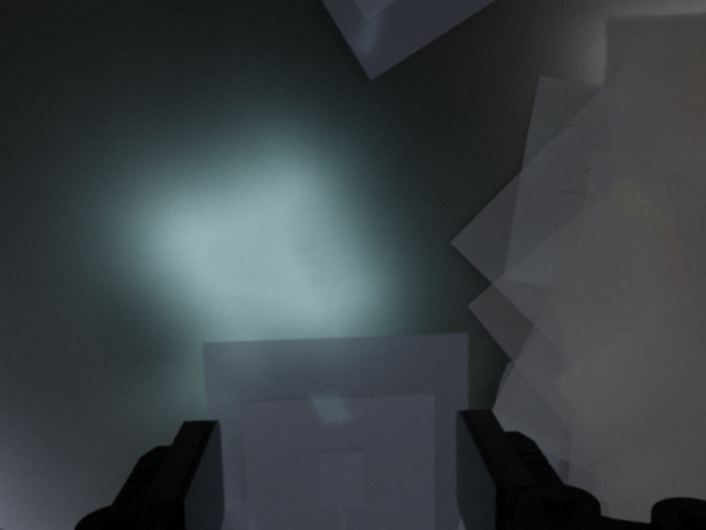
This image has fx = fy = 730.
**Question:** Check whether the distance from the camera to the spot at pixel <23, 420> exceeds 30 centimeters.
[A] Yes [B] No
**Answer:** [B]

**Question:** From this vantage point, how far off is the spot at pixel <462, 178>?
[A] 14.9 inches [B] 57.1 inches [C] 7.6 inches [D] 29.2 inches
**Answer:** [C]

